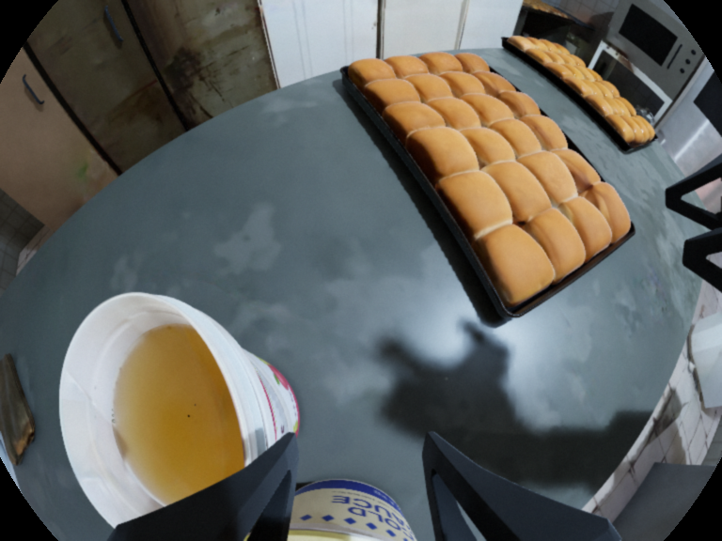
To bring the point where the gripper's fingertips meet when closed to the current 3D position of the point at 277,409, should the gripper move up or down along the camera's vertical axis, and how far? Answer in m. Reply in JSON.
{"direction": "down", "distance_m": 0.040}

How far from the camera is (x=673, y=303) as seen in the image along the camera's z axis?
31.4 cm

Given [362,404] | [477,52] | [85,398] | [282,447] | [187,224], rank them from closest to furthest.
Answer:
[282,447], [85,398], [362,404], [187,224], [477,52]

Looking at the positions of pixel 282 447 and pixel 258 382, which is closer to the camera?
pixel 282 447

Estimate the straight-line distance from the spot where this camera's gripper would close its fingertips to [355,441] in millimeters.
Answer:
214

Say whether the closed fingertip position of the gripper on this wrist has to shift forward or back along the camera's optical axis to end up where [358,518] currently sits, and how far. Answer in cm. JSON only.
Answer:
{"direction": "forward", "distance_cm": 5.6}

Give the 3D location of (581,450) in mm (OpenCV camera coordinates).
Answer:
(303, 247, 242)

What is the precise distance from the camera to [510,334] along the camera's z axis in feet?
1.024

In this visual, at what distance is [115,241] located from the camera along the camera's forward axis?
1.222 ft

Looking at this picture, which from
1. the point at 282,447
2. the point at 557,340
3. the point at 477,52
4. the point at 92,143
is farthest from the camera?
the point at 92,143

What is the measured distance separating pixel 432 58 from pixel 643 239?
59.7cm

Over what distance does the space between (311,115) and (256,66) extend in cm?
82.9

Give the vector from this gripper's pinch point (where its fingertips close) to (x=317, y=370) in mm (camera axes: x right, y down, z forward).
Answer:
(-49, 46, 208)

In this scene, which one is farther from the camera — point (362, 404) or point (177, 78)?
point (177, 78)

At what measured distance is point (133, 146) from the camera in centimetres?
86.4

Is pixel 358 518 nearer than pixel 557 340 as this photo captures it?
Yes

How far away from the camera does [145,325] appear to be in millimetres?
178

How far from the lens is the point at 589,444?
9.58 inches

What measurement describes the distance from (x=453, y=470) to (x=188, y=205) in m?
0.484

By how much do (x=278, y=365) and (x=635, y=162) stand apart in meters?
0.964

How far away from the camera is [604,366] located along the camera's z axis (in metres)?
0.285

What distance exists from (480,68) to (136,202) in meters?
0.786

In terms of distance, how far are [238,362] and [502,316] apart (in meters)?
0.301

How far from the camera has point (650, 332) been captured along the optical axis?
29.7 centimetres

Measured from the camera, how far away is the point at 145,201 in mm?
404

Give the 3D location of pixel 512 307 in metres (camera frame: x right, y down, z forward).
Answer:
(0.195, 0.048, 0.322)

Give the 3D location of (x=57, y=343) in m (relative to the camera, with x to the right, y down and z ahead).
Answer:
(-0.580, 0.139, 0.294)
